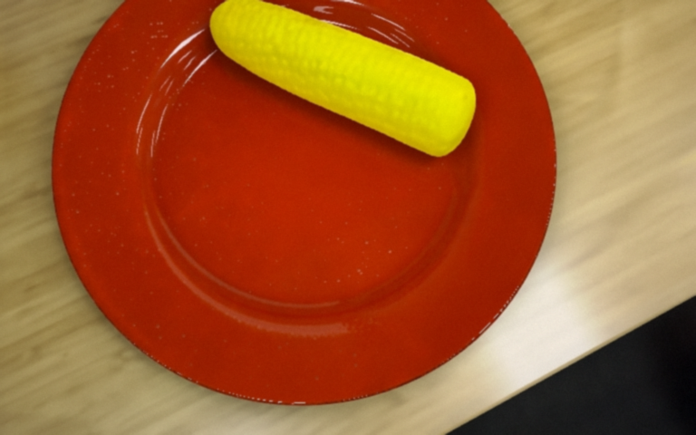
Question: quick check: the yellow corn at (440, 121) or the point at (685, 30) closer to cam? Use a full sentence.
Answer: Weighing the yellow corn at (440, 121) against the point at (685, 30) for camera distance, the nearer is the yellow corn at (440, 121).

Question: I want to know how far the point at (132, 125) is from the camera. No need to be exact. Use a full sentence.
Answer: Along the camera's viewing axis, the point at (132, 125) is 13 inches out.

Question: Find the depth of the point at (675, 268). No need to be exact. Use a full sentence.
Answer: From the viewpoint of this photo, the point at (675, 268) is 13 inches away.

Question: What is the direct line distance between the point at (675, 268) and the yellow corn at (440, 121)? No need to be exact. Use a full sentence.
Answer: The distance separating the point at (675, 268) and the yellow corn at (440, 121) is roughly 6 inches.

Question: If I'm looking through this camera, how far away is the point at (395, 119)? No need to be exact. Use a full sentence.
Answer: By my estimate, the point at (395, 119) is 12 inches from the camera.

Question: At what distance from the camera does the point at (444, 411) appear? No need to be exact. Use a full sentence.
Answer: The distance between the lens and the point at (444, 411) is 12 inches.

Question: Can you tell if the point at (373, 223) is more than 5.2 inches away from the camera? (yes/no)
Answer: Yes

